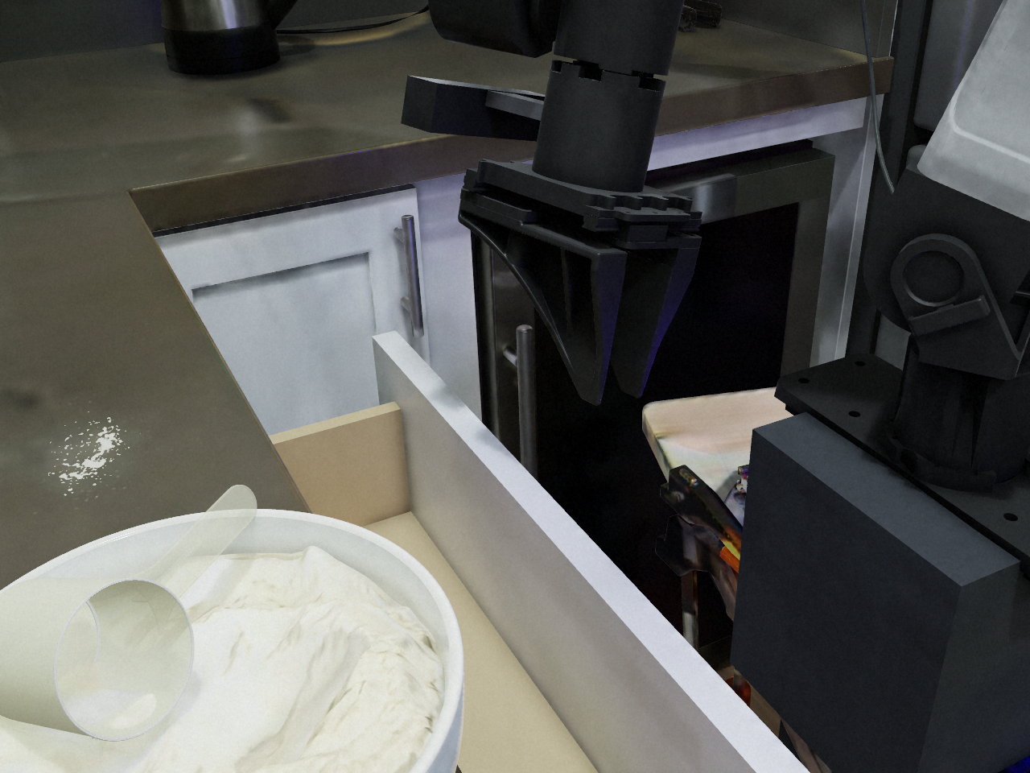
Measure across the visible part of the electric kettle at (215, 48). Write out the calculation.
Actual span ≈ 13.6 cm
Edges: (165, 50), (279, 46)
Span in pixels = √((279 − 165)² + (50 − 46)²) = 114 px
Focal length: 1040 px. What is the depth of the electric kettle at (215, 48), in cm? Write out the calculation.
Distance = focal length × actual span ÷ span in pixels = 1040 × 13.6 ÷ 114 = 124.1 cm
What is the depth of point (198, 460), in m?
0.528
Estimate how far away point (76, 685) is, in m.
0.345
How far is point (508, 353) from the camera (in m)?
1.166
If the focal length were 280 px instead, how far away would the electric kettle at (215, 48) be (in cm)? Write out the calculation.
Distance = focal length × actual span ÷ span in pixels = 280 × 13.6 ÷ 114 = 33.4 cm
